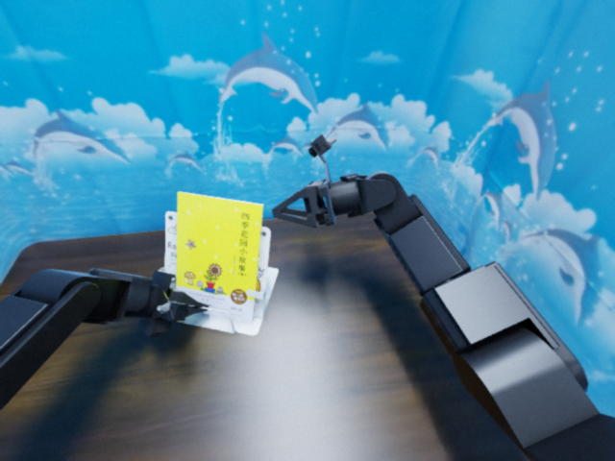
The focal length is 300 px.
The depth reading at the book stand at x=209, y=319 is 59.1 cm.
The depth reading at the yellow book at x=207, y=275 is 57.2 cm.
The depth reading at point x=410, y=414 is 48.7 cm.
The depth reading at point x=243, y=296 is 57.3 cm.
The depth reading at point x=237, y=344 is 56.0 cm.
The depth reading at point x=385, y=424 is 47.6 cm.
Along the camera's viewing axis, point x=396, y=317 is 60.7 cm out.
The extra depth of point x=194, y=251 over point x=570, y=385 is 25.3 cm.
